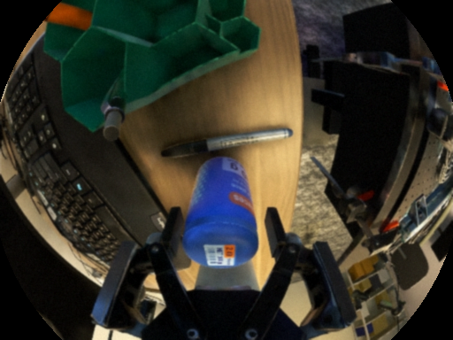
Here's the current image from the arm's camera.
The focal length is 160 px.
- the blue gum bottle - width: 2.0 inches
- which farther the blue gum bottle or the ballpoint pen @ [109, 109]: the blue gum bottle
